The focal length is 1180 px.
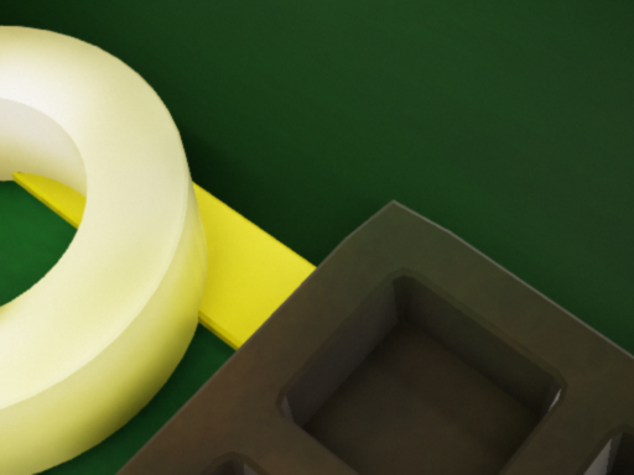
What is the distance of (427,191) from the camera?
16.81 inches

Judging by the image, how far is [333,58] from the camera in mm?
463

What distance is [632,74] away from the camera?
45.0 cm

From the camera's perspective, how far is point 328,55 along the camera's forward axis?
464 millimetres

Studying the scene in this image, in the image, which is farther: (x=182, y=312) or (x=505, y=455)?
(x=182, y=312)

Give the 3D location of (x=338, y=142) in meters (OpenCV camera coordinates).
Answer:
(0.008, -0.035, 0.441)

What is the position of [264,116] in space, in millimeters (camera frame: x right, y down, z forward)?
(-20, -46, 449)

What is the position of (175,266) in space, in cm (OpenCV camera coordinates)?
(-4.3, 0.9, 35.9)

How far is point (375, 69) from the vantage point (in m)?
0.46

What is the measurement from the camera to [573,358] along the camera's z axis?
342 mm

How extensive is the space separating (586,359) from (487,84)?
0.476 feet

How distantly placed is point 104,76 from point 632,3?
21.3cm

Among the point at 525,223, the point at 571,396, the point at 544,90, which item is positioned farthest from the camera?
the point at 544,90

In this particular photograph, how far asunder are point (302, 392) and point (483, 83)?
0.16 m

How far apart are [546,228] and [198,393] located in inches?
5.72

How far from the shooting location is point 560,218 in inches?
16.44

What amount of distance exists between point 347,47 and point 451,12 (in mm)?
45

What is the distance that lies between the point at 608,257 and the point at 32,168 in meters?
0.21

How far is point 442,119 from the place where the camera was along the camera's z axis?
444 millimetres

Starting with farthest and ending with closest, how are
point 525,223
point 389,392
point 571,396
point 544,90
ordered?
point 544,90 → point 525,223 → point 389,392 → point 571,396

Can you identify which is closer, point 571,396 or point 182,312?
point 571,396

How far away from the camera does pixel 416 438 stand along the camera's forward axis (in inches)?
14.11

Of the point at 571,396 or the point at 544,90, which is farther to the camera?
the point at 544,90
